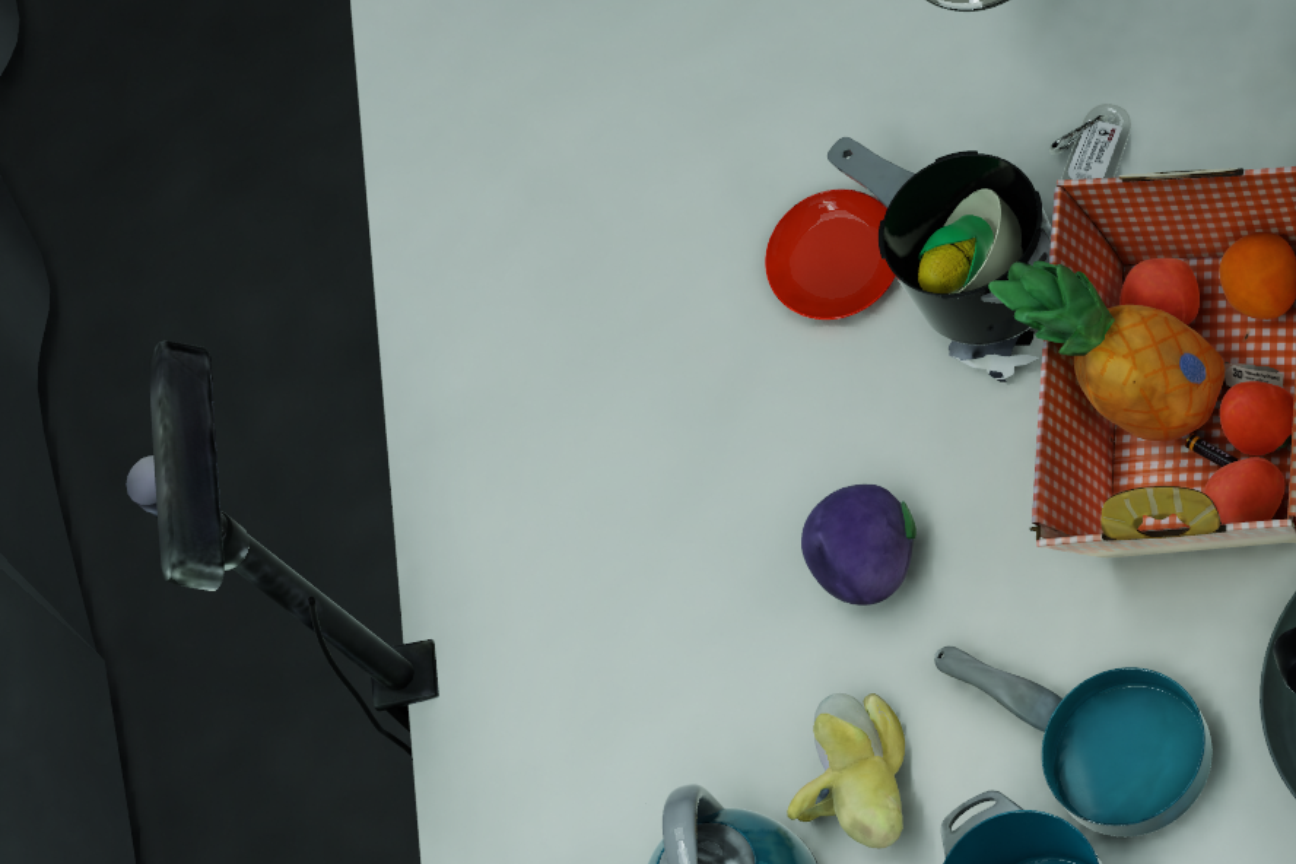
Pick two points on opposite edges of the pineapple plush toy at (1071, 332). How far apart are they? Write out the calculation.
Real span: about 17.3 cm
Edge pixels: (989, 290), (1214, 407)
Apparent span = sqrt((1214 - 989)^2 + (407 - 290)^2) = 254 px
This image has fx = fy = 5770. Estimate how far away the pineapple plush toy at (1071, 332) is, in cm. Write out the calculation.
Depth = focal length * real span / apparent span = 5770 * 17.3 / 254 = 393.0 cm
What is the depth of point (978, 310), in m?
3.95
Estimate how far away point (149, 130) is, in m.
5.21
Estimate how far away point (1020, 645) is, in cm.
392.7
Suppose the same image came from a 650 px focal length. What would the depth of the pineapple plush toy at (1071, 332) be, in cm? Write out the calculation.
Depth = focal length * real span / apparent span = 650 * 17.3 / 254 = 44.3 cm
